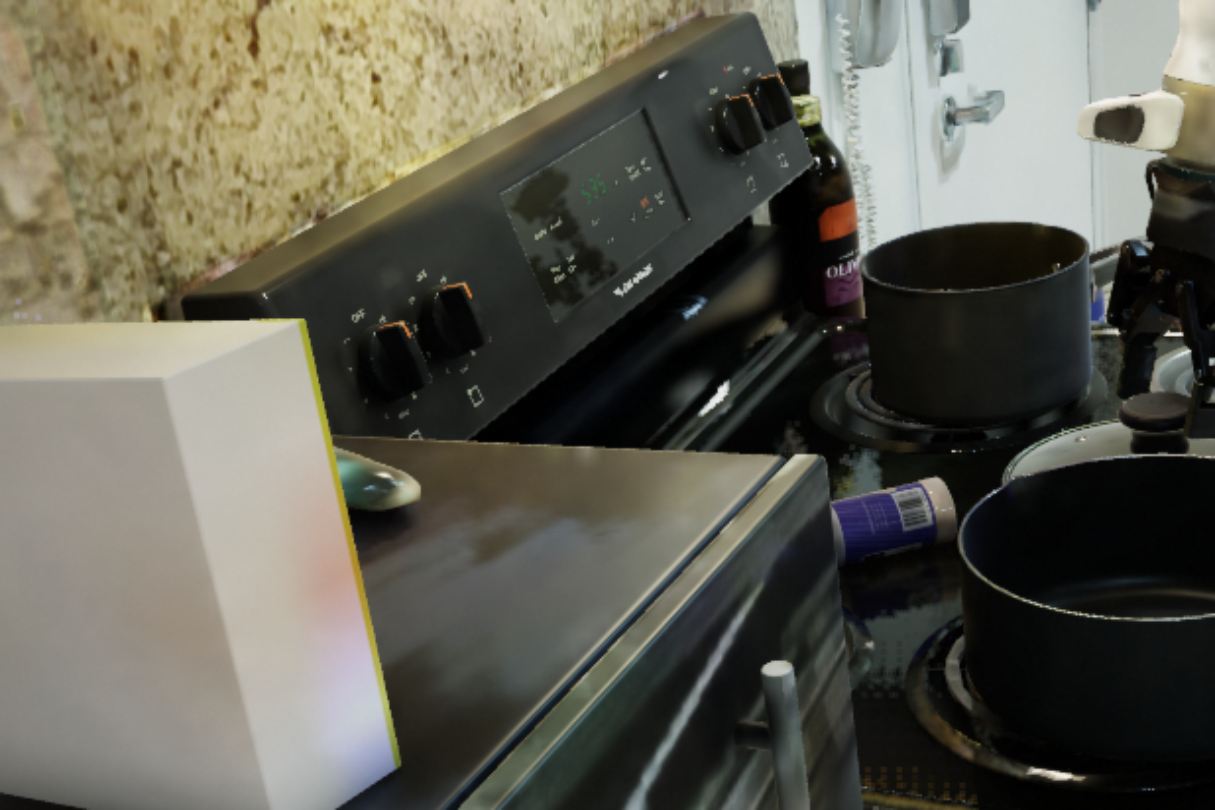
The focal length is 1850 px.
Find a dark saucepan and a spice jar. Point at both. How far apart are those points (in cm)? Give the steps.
Dark saucepan: at (1009, 339), depth ≈ 137.8 cm
Spice jar: at (899, 520), depth ≈ 123.8 cm
Offset in the image plane ≈ 17.3 cm
Depth offset = 137.8 − 123.8 = 14.0 cm
Straight-line distance = √(offset in the image plane² + depth offset²) = √(17.3² + 14.0²) = 22.3 cm
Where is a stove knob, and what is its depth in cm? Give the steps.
Pixel: (447, 317)
Opposite edges: (436, 287), (469, 353)
Apparent size = √((469 − 436)² + (353 − 287)²) = 74 px
True size ≈ 4.6 cm
Distance from the camera = focal length × true size ÷ apparent size = 1850 × 4.6 ÷ 74 = 115.0 cm
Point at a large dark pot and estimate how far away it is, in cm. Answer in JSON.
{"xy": [1172, 622], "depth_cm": 92.1}
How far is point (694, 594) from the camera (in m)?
0.74
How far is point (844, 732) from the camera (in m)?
0.90
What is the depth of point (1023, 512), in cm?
110.3
